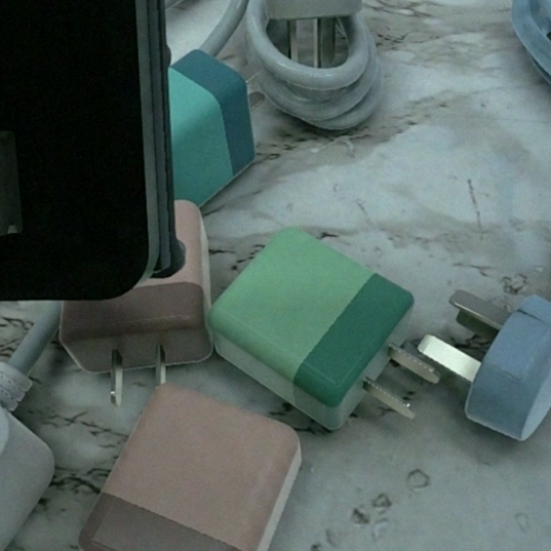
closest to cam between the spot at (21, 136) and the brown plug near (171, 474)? spot at (21, 136)
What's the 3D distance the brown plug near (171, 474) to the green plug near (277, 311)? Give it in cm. 5.1
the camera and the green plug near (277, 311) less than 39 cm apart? yes
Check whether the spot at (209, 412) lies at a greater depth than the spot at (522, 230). no
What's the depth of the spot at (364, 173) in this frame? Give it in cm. 23.9
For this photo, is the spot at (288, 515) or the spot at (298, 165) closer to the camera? spot at (288, 515)
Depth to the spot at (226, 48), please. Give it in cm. 28.1
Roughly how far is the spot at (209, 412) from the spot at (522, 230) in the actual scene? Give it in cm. 12.5
